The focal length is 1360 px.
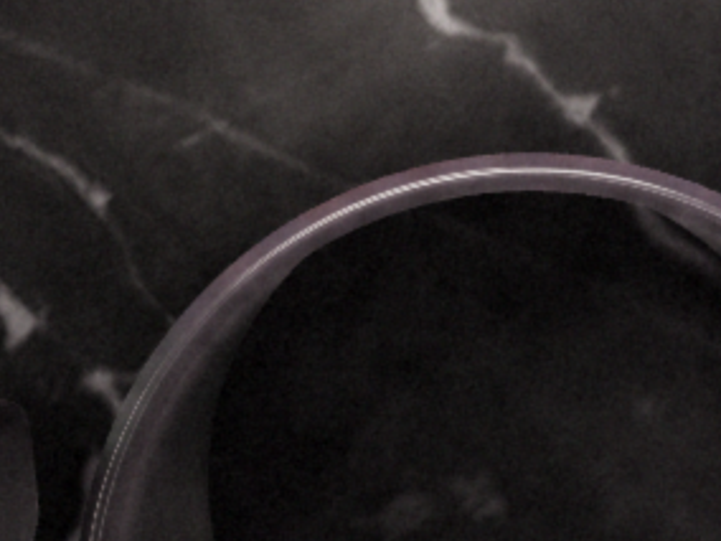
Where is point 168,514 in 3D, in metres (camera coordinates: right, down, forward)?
(-0.015, 0.019, 0.112)

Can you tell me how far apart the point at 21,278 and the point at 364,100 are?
0.04 metres

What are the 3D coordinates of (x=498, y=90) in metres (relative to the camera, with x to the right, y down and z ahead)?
(0.013, -0.016, 0.123)

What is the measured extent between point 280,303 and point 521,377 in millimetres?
23

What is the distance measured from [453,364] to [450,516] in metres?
0.01

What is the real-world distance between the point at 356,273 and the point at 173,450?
26 mm

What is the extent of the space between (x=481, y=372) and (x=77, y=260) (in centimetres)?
3.8

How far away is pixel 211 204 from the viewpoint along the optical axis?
0.13 m

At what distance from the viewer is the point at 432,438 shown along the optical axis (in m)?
0.13

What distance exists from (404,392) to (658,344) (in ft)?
0.08

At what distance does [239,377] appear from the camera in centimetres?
12.8

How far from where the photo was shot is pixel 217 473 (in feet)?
0.42

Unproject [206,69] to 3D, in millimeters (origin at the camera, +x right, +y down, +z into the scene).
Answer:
(-14, -18, 125)

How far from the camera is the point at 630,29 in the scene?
122mm

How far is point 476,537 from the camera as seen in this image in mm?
128

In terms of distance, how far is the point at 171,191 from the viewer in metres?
0.13

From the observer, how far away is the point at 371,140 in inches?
4.91

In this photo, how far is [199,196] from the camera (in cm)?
12.6
